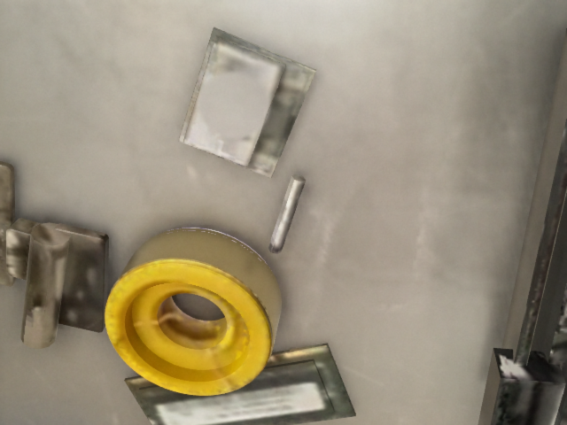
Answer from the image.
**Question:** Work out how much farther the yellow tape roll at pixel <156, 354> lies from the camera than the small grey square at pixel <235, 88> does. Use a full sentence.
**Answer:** The additional distance from the camera to the yellow tape roll at pixel <156, 354>, beyond the small grey square at pixel <235, 88>, is 30 mm.

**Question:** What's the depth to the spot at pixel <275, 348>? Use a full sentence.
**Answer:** From where the picture was taken, the spot at pixel <275, 348> is about 179 mm away.

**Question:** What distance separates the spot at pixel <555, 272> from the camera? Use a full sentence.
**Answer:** The spot at pixel <555, 272> sits 134 mm from the camera.

